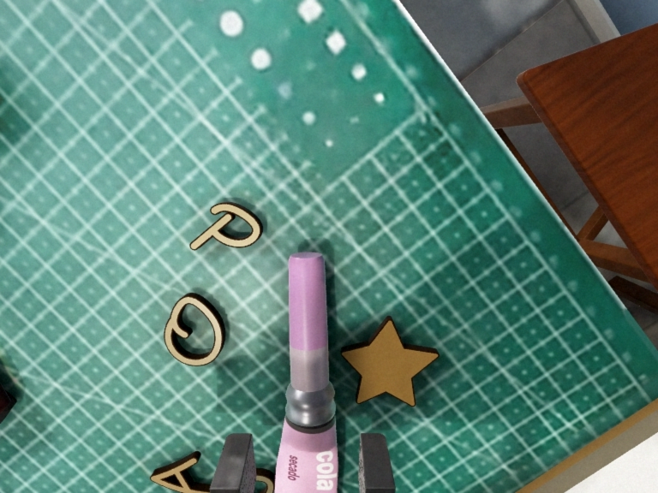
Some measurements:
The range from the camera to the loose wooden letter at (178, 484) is 0.138 m.
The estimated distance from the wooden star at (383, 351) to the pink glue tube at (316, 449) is 0.037 m.
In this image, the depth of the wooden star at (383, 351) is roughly 0.123 m.
